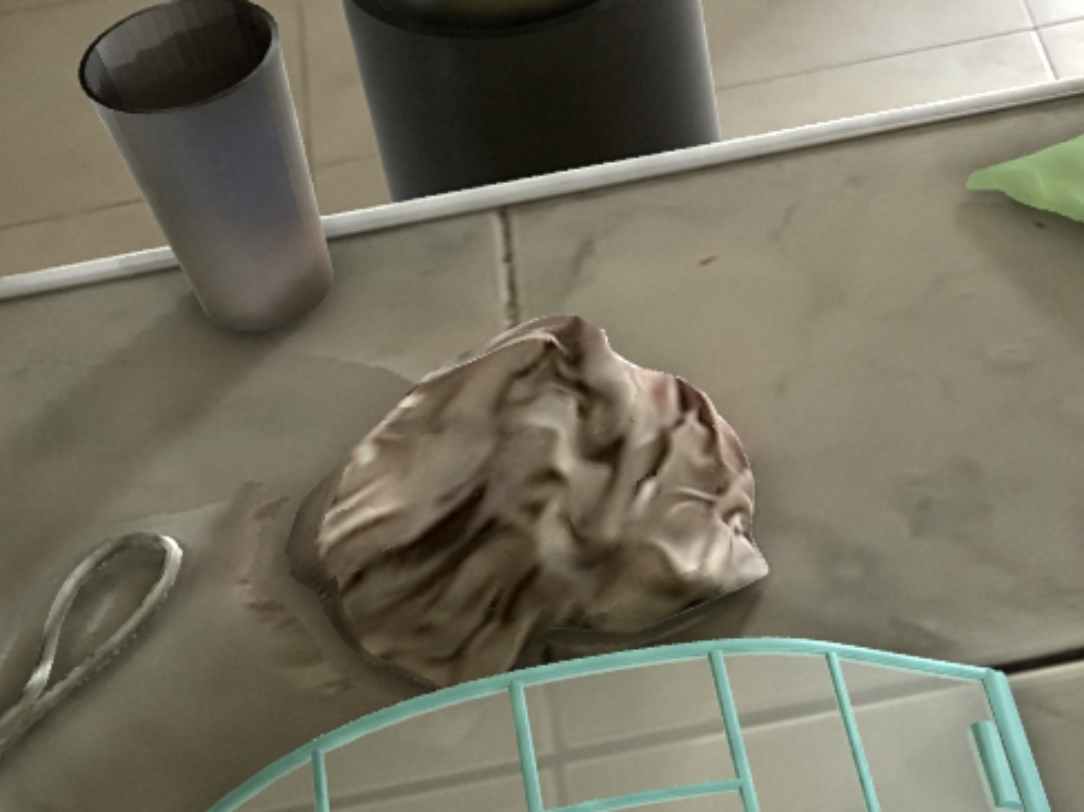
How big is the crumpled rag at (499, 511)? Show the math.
Physical size ~ 13.6 cm
Edge pixels: (315, 591), (720, 417)
Apparent size = sqrt((720 - 315)**2 + (591 - 417)**2) = 441 px
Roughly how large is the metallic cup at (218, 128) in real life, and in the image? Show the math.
Physical size ~ 11.6 cm
Edge pixels: (152, 7), (315, 304)
Apparent size = sqrt((315 - 152)**2 + (304 - 7)**2) = 339 px
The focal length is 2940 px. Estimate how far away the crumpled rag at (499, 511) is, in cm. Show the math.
Depth = focal length * physical size / apparent size = 2940 * 13.6 / 441 = 90.7 cm
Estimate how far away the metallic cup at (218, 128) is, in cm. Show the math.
Depth = focal length * physical size / apparent size = 2940 * 11.6 / 339 = 100.6 cm
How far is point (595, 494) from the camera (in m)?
0.91
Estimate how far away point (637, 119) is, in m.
1.30
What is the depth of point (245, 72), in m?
1.01
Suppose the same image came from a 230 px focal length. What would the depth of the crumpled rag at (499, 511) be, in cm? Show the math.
Depth = focal length * physical size / apparent size = 230 * 13.6 / 441 = 7.1 cm
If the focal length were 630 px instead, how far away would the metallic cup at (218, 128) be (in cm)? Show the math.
Depth = focal length * physical size / apparent size = 630 * 11.6 / 339 = 21.6 cm
